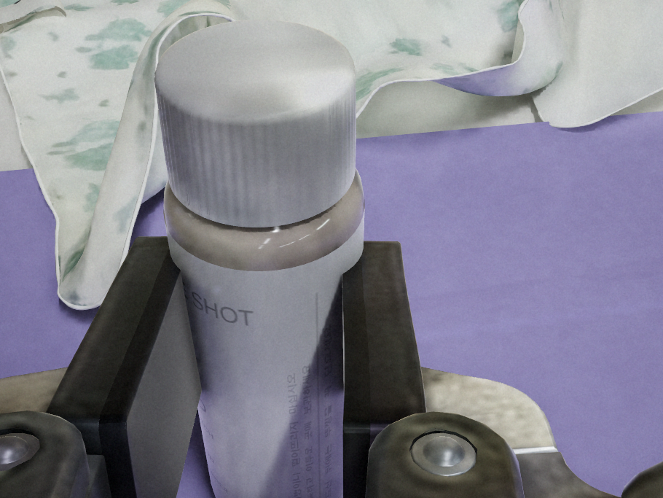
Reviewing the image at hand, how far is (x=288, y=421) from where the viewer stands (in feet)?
0.353

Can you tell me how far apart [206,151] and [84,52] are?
0.587ft

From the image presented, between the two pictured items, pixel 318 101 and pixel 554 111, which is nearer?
pixel 318 101

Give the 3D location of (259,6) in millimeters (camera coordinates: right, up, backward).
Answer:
(-17, 58, -196)

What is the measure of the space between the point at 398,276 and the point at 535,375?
0.228 ft

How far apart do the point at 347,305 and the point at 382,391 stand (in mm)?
15

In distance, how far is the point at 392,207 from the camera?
0.191m

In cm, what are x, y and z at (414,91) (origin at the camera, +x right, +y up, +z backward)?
(2.4, 4.5, -23.4)

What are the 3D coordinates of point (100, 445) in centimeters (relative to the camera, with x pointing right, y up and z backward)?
(-2.0, -1.7, -7.2)

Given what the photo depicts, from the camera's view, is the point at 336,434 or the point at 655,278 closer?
the point at 336,434

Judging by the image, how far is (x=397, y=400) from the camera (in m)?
0.075

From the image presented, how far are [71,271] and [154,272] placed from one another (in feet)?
0.250

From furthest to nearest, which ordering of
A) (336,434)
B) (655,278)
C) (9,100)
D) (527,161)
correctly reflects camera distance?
(9,100), (527,161), (655,278), (336,434)

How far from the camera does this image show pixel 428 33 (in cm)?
24.5

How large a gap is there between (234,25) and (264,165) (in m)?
0.020

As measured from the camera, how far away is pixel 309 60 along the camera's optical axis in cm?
8.6

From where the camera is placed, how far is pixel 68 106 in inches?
8.74

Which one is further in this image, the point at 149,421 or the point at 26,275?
the point at 26,275

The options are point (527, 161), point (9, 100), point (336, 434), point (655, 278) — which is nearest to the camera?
point (336, 434)

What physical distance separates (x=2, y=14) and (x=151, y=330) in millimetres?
199

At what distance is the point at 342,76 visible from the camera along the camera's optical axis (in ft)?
0.273

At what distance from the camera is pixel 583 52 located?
0.221 m

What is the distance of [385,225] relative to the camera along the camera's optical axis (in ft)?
0.609
